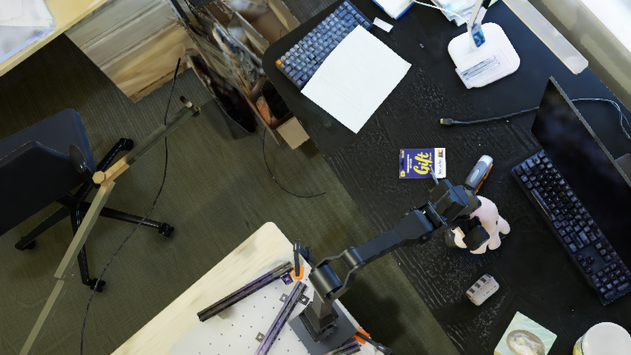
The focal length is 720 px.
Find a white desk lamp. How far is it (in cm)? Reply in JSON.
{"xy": [485, 39], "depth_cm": 219.8}
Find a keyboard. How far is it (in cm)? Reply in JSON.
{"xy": [323, 34], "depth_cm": 228.3}
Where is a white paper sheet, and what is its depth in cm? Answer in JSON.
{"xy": [362, 88], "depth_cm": 222.6}
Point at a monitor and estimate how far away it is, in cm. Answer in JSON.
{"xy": [565, 126], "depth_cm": 174.9}
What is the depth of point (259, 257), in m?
2.100
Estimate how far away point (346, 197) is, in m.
2.904
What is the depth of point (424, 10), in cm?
228.6
